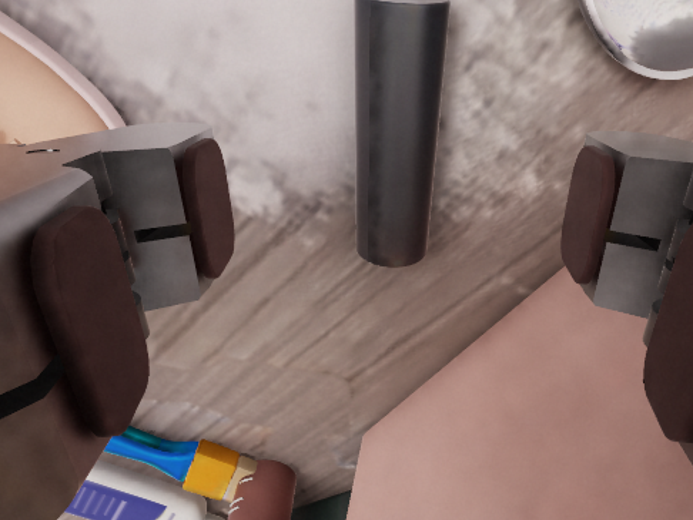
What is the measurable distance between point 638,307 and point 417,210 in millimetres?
103

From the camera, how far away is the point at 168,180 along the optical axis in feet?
0.378

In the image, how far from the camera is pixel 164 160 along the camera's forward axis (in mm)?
114

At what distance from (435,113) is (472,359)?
0.121 meters

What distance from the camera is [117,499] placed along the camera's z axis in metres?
0.332

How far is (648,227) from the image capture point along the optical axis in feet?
0.341

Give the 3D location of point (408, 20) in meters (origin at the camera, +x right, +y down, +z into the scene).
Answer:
(0.021, -0.067, 0.168)

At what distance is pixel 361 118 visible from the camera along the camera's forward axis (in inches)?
7.46

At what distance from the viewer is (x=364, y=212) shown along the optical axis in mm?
205

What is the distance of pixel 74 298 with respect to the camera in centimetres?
6.6

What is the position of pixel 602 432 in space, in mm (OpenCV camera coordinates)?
(84, 56, 148)

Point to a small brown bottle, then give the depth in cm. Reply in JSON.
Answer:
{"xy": [260, 507], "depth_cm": 29.3}

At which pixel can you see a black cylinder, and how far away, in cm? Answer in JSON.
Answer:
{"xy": [395, 97], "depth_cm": 17.9}

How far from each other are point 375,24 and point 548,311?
0.131 meters

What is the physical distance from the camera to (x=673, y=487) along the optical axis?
116mm

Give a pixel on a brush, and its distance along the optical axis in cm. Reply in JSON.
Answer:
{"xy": [198, 469], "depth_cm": 31.7}

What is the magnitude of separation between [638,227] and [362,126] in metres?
0.107
